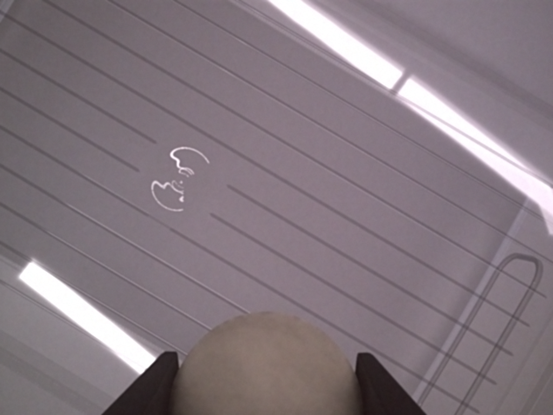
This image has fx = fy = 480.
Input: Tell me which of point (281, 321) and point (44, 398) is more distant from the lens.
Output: point (44, 398)
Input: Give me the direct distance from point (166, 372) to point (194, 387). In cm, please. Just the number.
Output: 0.8
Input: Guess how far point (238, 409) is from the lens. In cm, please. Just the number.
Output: 8.2
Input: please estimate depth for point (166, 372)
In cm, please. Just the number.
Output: 9.2
